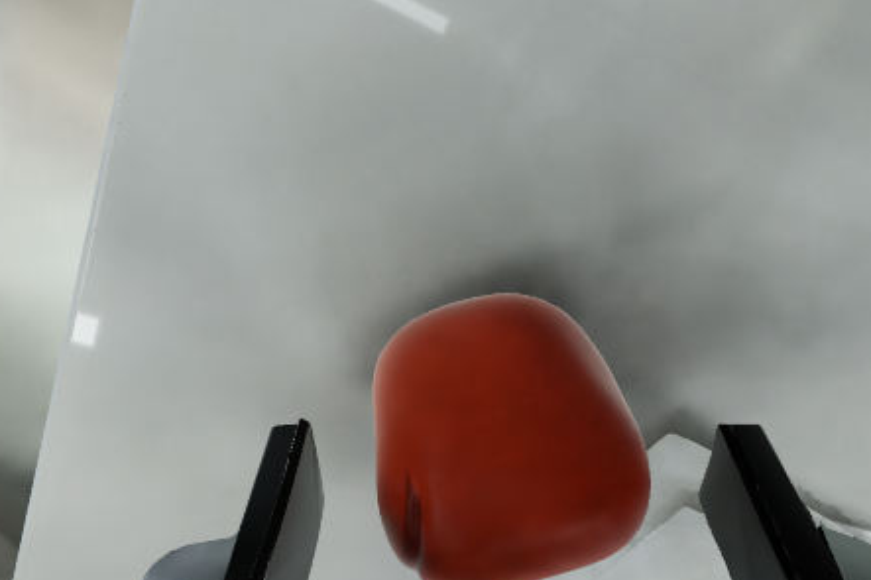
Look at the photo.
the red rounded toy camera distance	103 mm
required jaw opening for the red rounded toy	43 mm
